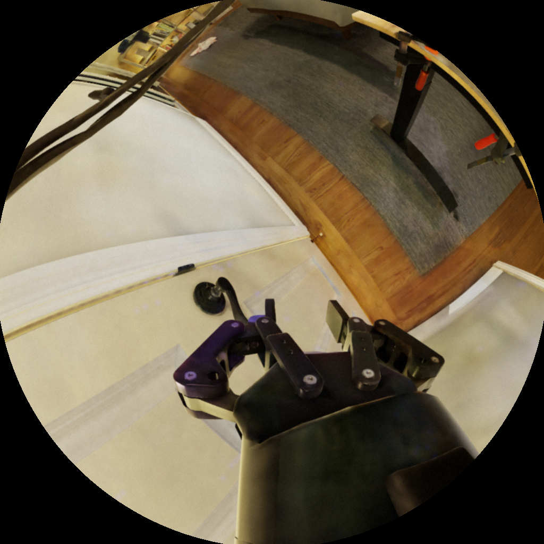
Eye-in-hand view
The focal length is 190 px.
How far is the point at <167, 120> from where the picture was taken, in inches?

27.6 in

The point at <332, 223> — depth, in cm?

105.4 cm

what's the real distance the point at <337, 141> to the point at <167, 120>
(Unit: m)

0.983 m

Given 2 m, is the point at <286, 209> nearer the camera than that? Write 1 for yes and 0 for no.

1

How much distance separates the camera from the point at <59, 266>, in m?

0.134 m

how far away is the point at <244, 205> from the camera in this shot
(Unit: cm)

69.2 cm

